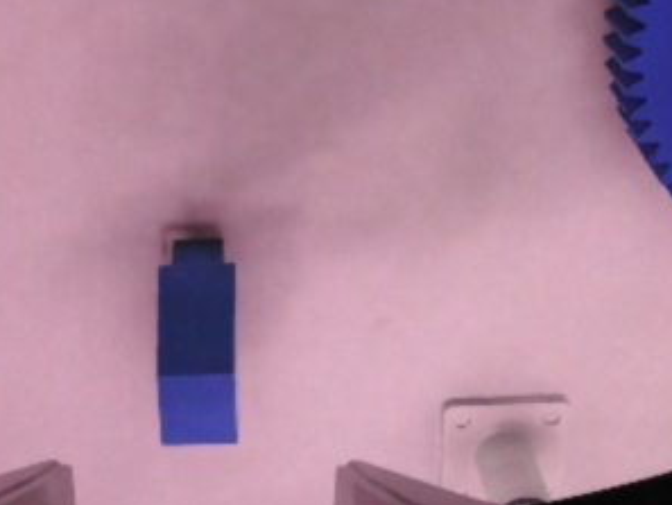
<question>Next: depth of the point at column 453, row 300 minus depth of the blue block at column 211, row 334.
(A) 2.4 centimetres (B) 1.2 centimetres (C) 0.6 centimetres (D) 4.7 centimetres</question>
<answer>A</answer>
<question>Next: depth of the point at column 66, row 78 minus depth of the point at column 623, row 490.
(A) 7.4 centimetres (B) 28.3 centimetres (C) 14.5 centimetres</question>
<answer>C</answer>
<question>What distance is the point at column 401, row 232 from the camera at?
(A) 10.5 centimetres (B) 17.5 centimetres (C) 49.1 centimetres (D) 29.3 centimetres</question>
<answer>B</answer>
<question>For this image, determine the depth of the point at column 489, row 431.
(A) 34.7 centimetres (B) 18.9 centimetres (C) 63.6 centimetres</question>
<answer>B</answer>
<question>Estimate the distance that separates the point at column 453, row 300 and the point at column 623, row 490.
(A) 16.4 centimetres (B) 23.1 centimetres (C) 11.6 centimetres (D) 8.2 centimetres</question>
<answer>A</answer>
<question>For this image, determine the depth of the point at column 247, row 352.
(A) 1.8 centimetres (B) 8.5 centimetres (C) 18.2 centimetres (D) 3.9 centimetres</question>
<answer>C</answer>
<question>Quick one: depth of the point at column 297, row 116?
(A) 28.2 centimetres (B) 16.7 centimetres</question>
<answer>B</answer>
